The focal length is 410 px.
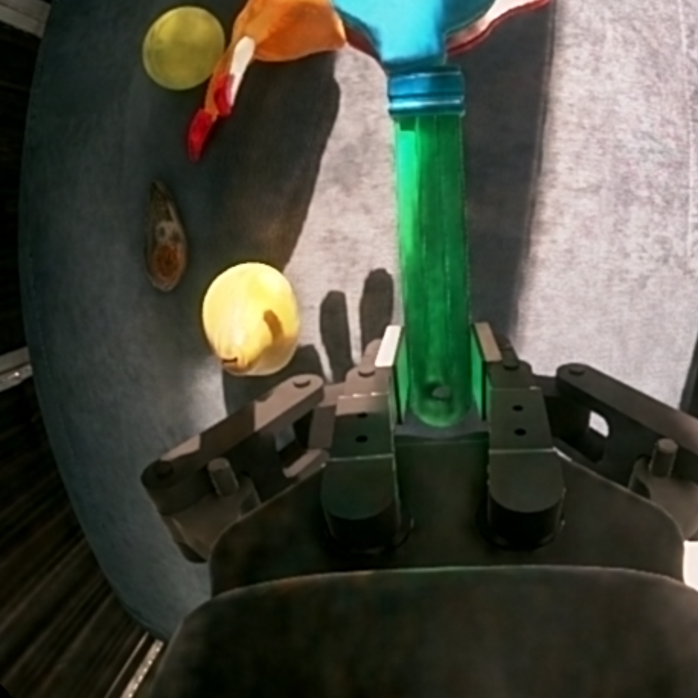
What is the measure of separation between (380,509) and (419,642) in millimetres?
36

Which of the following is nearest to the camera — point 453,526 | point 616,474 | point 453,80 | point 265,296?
point 453,526

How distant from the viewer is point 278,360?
10.42 inches

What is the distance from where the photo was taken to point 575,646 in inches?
0.76

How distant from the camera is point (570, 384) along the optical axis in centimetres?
9.5

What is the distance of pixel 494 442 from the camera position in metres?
0.072

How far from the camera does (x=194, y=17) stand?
20.7 cm

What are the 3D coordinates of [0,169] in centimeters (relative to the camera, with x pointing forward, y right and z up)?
(39.4, -51.5, 21.4)

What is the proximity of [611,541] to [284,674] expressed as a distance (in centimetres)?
5.4

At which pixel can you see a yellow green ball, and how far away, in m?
[177, 38], 0.208 m

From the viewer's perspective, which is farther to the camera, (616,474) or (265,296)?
(265,296)

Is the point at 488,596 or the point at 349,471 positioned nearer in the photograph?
the point at 488,596

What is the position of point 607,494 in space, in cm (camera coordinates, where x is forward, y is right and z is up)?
(5.9, 4.4, -2.8)

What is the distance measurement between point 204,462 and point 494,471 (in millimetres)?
61

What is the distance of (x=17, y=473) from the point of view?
444 mm

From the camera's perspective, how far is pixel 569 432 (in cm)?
10.1

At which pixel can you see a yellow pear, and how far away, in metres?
(236, 304), 0.242 metres

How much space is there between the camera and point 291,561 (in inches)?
2.37

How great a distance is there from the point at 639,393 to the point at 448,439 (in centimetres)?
5.0
